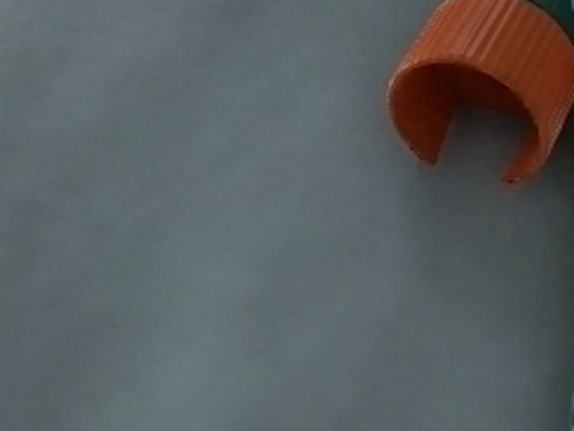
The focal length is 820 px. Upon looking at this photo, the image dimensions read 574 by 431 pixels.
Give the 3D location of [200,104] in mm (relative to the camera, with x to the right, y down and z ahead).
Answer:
(-15, -20, 157)

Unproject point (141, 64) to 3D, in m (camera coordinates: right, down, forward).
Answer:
(-0.027, -0.029, 0.172)

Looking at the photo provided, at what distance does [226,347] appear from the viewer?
124mm

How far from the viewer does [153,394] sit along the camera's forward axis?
124mm

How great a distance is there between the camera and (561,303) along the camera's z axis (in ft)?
0.369

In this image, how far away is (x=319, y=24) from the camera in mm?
160

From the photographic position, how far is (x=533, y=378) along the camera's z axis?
10.8cm

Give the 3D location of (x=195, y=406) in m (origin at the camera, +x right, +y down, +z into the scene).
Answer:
(-0.013, 0.027, 0.121)

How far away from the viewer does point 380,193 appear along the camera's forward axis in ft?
0.428

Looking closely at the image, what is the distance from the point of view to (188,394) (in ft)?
0.400

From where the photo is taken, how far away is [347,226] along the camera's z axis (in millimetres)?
129

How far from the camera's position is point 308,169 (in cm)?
13.8
